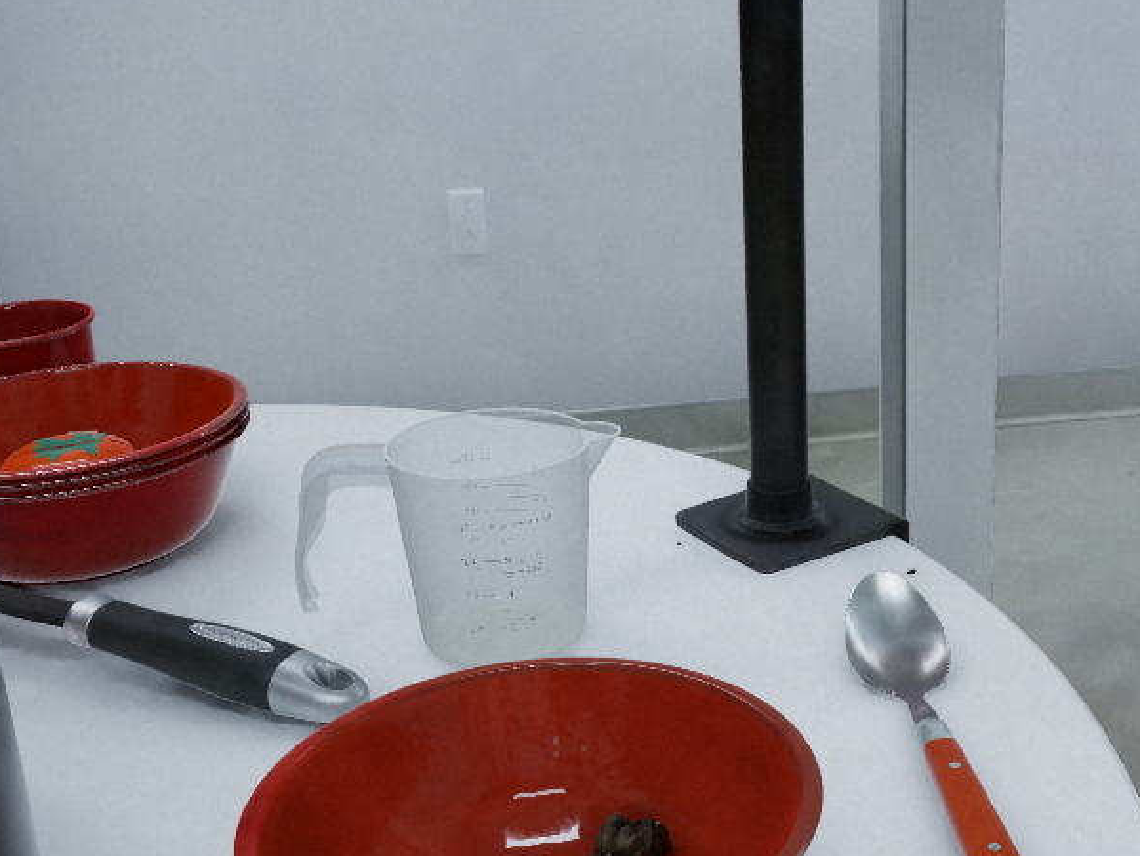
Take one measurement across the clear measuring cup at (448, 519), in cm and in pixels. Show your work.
Real size ≈ 10.0 cm
Edge pixels: (426, 644), (469, 410)
Apparent size = √((469 − 426)² + (644 − 410)²) = 238 px
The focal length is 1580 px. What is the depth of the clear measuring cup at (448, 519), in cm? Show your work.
Distance from the camera = focal length × real size / apparent size = 1580 × 10.0 / 238 = 66.4 cm
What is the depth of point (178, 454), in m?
0.701
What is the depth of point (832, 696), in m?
0.610
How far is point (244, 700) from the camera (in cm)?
59.8
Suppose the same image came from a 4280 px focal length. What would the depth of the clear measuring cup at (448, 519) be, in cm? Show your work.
Distance from the camera = focal length × real size / apparent size = 4280 × 10.0 / 238 = 179.8 cm
